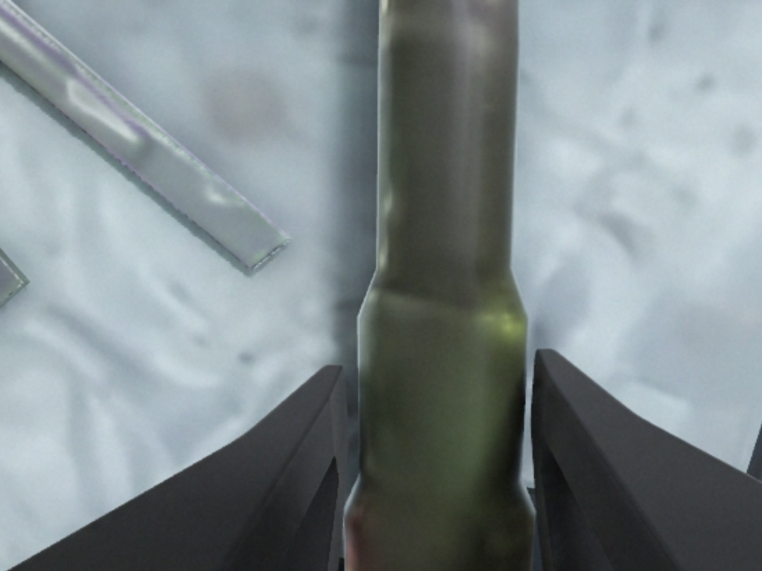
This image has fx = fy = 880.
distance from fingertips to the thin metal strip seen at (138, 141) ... 0.069 m
